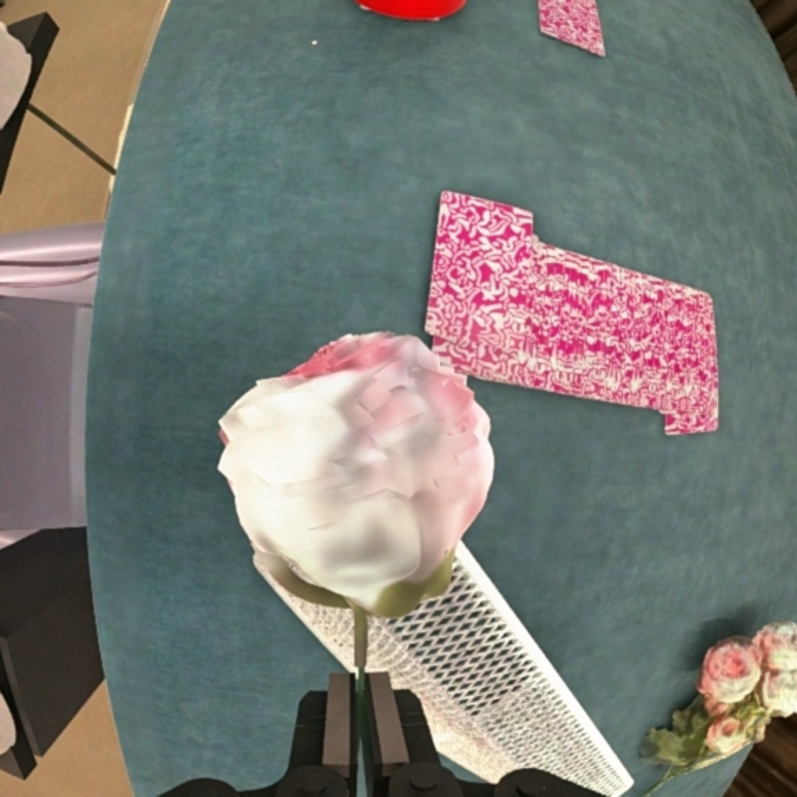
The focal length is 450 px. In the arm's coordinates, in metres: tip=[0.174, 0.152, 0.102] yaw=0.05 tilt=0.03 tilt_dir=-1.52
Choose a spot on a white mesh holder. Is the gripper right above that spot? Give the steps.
White mesh holder: pixel (465, 742)
Going straight down, the gripper lands at: (346, 532)
Offset right in the picture ≈ 0.055 m
Offset up in the picture ≈ -0.081 m
Picture right, in the arm's axes = (cos(yaw), sin(yaw)) = (cos(0.05), sin(0.05)) = (0.999, 0.050)
Picture up, in the arm's axes = (-sin(yaw), cos(yaw)) = (-0.050, 0.999)
Move = offset right × picture right + offset up × picture up = 0.055 × (0.999, 0.050) + (-0.081) × (-0.050, 0.999) = (0.059, -0.078) m
Goal = tip + move = (0.174, 0.152) + (0.059, -0.078) = (0.233, 0.074) m
Length of the move = √(0.059² + (-0.078)²) = 0.098 m
Lined up (within 0.02 m)? 0.098 ≥ 0.02, so no
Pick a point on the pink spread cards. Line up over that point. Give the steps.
Pink spread cards: pixel (685, 424)
Going straight down, the gripper lands at: (346, 532)
Offset right in the picture ≈ 0.237 m
Offset up in the picture ≈ 0.060 m
Picture right, in the arm's axes = (cos(yaw), sin(yaw)) = (cos(0.05), sin(0.05)) = (0.999, 0.050)
Picture up, in the arm's axes = (-sin(yaw), cos(yaw)) = (-0.050, 0.999)
Move = offset right × picture right + offset up × picture up = 0.237 × (0.999, 0.050) + 0.060 × (-0.050, 0.999) = (0.234, 0.072) m
Goal = tip + move = (0.174, 0.152) + (0.234, 0.072) = (0.408, 0.224) m
Length of the move = √(0.234² + 0.072²) = 0.245 m
Lined up before moving (within 0.02 m)? 0.245 ≥ 0.02, so no
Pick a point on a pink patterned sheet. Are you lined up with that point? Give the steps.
Pink patterned sheet: pixel (475, 249)
Going straight down, the gripper lands at: (346, 532)
Offset right in the picture ≈ 0.074 m
Offset up in the picture ≈ 0.162 m
Picture right, in the arm's axes = (cos(yaw), sin(yaw)) = (cos(0.05), sin(0.05)) = (0.999, 0.050)
Picture up, in the arm's axes = (-sin(yaw), cos(yaw)) = (-0.050, 0.999)
Move = offset right × picture right + offset up × picture up = 0.074 × (0.999, 0.050) + 0.162 × (-0.050, 0.999) = (0.066, 0.166) m
Goal = tip + move = (0.174, 0.152) + (0.066, 0.166) = (0.240, 0.318) m
Length of the move = √(0.066² + 0.166²) = 0.179 m
Lined up (within 0.02 m)? 0.179 ≥ 0.02, so no
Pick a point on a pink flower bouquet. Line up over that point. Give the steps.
Pink flower bouquet: pixel (734, 695)
Going straight down, the gripper lands at: (346, 532)
Offset right in the picture ≈ 0.297 m
Offset up in the picture ≈ -0.147 m
Picture right, in the arm's axes = (cos(yaw), sin(yaw)) = (cos(0.05), sin(0.05)) = (0.999, 0.050)
Picture up, in the arm's axes = (-sin(yaw), cos(yaw)) = (-0.050, 0.999)
Move = offset right × picture right + offset up × picture up = 0.297 × (0.999, 0.050) + (-0.147) × (-0.050, 0.999) = (0.304, -0.132) m
Goal = tip + move = (0.174, 0.152) + (0.304, -0.132) = (0.478, 0.020) m
Length of the move = √(0.304² + (-0.132)²) = 0.331 m
Lined up before moving (within 0.02 m)? 0.331 ≥ 0.02, so no
